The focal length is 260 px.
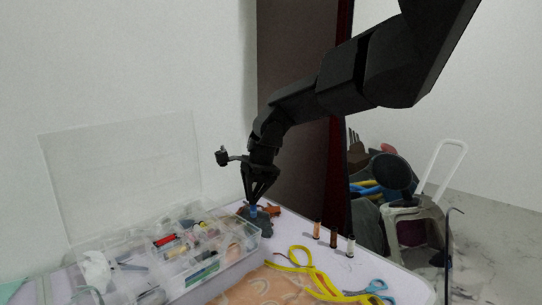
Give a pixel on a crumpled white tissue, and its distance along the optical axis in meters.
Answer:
(95, 267), 0.515 meters

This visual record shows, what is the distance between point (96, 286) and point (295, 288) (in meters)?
0.390

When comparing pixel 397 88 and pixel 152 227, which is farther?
pixel 152 227

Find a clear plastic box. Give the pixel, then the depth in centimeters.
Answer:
(97, 171), 58.2 centimeters

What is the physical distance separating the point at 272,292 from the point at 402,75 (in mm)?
437

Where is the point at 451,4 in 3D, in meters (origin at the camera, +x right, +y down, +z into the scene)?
(0.165, -0.135, 0.235)

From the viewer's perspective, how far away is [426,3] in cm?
23.9

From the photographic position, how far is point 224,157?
1.784 ft

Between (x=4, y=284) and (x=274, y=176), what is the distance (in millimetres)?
582

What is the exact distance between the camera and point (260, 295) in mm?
489

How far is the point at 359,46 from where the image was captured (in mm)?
407

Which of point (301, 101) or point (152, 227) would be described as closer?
point (301, 101)

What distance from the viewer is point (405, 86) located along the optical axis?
0.354m

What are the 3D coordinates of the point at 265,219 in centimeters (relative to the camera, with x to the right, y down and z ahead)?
(-1.5, 19.5, 74.2)

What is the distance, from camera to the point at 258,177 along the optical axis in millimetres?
563

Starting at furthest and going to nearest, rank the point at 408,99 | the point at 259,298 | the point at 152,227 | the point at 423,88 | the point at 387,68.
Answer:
the point at 152,227 → the point at 259,298 → the point at 408,99 → the point at 423,88 → the point at 387,68

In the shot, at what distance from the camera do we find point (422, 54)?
29.5cm

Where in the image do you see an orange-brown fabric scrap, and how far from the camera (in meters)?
(276, 210), 0.801 meters

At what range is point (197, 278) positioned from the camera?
514mm

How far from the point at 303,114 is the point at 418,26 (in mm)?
278

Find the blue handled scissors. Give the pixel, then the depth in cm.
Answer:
(372, 288), 51.2 cm
